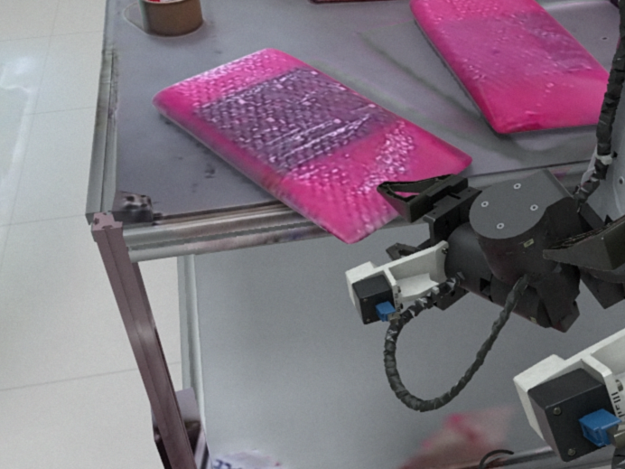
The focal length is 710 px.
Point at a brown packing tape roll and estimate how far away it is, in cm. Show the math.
Location: (158, 0)
Edges: (140, 12), (200, 3)
Size in the image = sqrt((200 - 140)**2 + (12 - 3)**2) = 61 px
Actual size ~ 8.8 cm
Depth = focal length * actual size / size in the image = 710 * 8.8 / 61 = 102.4 cm
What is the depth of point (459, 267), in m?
0.61
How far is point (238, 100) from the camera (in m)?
0.84
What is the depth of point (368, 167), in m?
0.75
